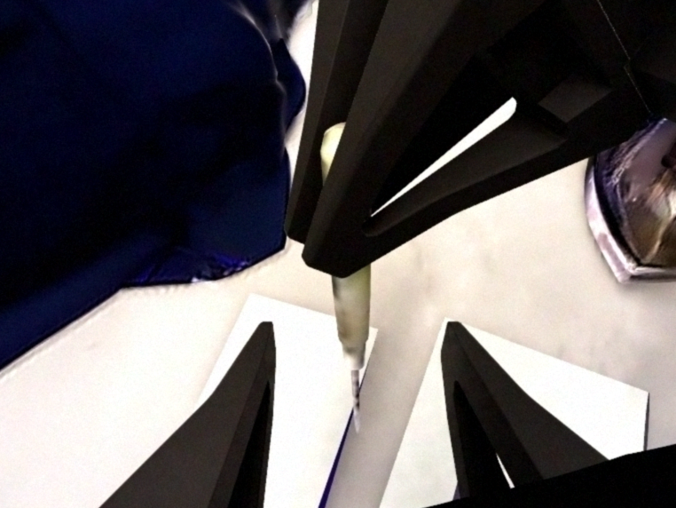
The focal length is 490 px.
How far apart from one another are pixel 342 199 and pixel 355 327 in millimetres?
53

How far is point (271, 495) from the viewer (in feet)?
0.933

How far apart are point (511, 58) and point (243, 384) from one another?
82 millimetres

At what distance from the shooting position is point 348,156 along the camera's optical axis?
10.1 cm

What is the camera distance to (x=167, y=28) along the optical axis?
34.3cm

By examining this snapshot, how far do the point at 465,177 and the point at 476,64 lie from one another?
3.1cm

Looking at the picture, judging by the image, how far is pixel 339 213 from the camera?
0.109m

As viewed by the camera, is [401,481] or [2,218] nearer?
[401,481]

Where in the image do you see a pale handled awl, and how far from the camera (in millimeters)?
(351, 333), 149 millimeters

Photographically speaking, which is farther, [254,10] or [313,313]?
[254,10]

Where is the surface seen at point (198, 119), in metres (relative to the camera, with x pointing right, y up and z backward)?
(-0.101, 0.097, -0.357)

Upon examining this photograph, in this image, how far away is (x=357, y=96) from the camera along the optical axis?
9.8 centimetres

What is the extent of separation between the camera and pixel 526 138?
4.51 inches

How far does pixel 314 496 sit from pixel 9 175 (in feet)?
0.912

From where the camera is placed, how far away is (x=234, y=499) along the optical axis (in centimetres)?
10.9

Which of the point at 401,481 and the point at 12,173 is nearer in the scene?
the point at 401,481

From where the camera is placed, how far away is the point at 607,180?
1.258ft

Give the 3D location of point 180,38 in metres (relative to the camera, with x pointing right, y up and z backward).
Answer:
(-0.111, 0.151, -0.347)
